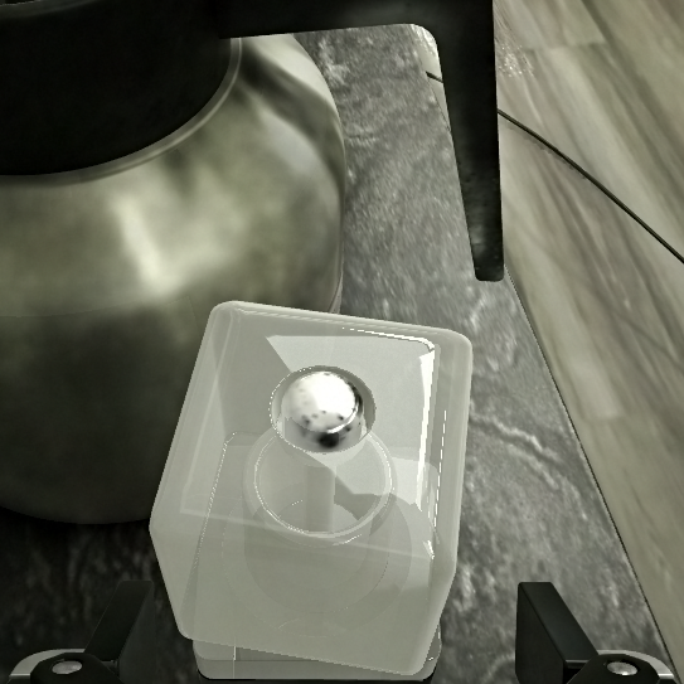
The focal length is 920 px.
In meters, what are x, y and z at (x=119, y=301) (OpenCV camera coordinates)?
(-0.054, -0.010, 0.221)

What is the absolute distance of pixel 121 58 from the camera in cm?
20.4

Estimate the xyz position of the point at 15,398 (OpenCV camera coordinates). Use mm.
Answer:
(-84, 15, 234)

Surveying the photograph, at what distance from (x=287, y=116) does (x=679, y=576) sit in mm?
1140

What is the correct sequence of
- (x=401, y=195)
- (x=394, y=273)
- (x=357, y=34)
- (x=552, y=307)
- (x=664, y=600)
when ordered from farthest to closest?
(x=552, y=307)
(x=664, y=600)
(x=357, y=34)
(x=401, y=195)
(x=394, y=273)

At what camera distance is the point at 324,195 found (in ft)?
0.839

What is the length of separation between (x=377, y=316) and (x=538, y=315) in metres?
1.180

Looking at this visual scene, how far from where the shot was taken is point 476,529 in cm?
30.2

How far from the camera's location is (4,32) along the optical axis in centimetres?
18.8

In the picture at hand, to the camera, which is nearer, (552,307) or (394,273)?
(394,273)

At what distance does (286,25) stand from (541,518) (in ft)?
0.575

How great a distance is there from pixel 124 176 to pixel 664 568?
3.843ft

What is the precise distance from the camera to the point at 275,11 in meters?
0.226

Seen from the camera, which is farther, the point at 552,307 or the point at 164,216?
the point at 552,307

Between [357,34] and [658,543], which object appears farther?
[658,543]

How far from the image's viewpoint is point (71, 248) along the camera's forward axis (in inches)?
8.62

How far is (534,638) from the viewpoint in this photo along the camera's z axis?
0.179 m

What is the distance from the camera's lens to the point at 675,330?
1488 mm

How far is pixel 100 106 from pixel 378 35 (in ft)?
0.940

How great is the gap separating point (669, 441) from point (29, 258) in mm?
1278

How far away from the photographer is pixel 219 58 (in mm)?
236

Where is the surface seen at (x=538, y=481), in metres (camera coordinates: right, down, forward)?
(0.067, 0.048, 0.314)

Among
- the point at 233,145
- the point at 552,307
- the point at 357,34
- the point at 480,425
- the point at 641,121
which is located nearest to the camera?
the point at 233,145
